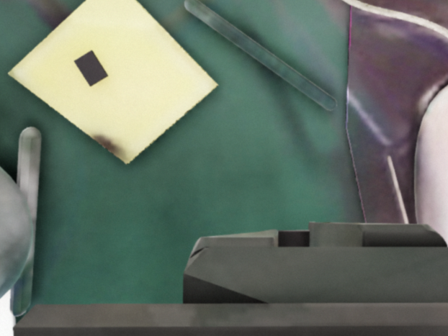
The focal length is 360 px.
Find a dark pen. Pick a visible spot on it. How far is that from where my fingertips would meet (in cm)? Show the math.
Where the fingertips would meet: at (292, 240), depth: about 16.1 cm
Dark pen: at (243, 39), depth: about 18.2 cm
Forward = object depth - fingertip depth = 18.2 - 16.1 = 2.1 cm
Right of the fingertips: about -2.3 cm
Down from the fingertips: about -9.5 cm
Straight-line distance = sqrt(forward^2 + right^2 + down^2) = sqrt(2.1^2 + (-2.3)^2 + (-9.5)^2) = 10.0 cm
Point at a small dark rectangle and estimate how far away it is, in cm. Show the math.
Pixel: (93, 74)
Edges: (82, 55), (99, 81)
Size in the image = sqrt((99 - 82)^2 + (81 - 55)^2) = 31 px
Real size: about 1.5 cm
Depth = focal length * real size / size in the image = 360 * 1.5 / 31 = 17.4 cm
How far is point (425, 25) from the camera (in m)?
0.181
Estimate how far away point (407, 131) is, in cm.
19.3
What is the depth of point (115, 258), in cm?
20.8
